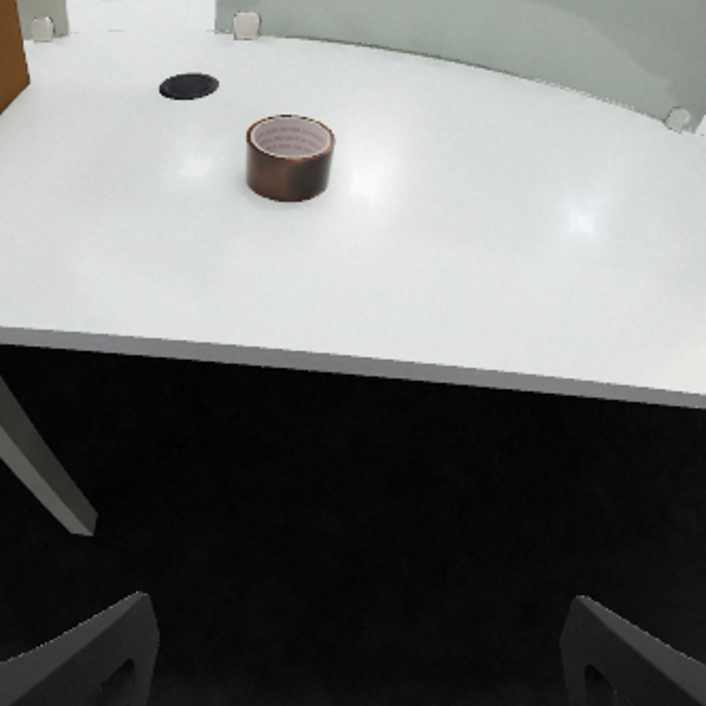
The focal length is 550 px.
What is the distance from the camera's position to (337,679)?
0.902 m

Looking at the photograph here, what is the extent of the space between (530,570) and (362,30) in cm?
107.2

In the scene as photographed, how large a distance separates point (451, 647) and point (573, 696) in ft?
3.346

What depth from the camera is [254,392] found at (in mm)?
1243

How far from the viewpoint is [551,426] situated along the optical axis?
1.308 m

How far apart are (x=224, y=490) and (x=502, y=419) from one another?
2.201 ft

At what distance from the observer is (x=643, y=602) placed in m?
1.058

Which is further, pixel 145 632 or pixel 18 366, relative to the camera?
pixel 18 366

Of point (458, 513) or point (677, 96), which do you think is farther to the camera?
point (458, 513)

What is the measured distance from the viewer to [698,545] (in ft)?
3.809

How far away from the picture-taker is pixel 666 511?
1.208 metres

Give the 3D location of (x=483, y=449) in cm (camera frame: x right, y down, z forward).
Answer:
(30.2, 22.2, 124.2)

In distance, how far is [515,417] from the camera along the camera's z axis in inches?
51.47

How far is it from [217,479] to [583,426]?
90.1cm

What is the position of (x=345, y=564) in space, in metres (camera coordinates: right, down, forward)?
(-0.015, 0.417, 1.040)

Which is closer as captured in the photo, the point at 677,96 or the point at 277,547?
the point at 677,96

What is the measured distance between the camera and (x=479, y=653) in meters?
0.962

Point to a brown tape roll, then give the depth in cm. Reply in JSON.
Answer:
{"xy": [296, 171], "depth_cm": 48.6}
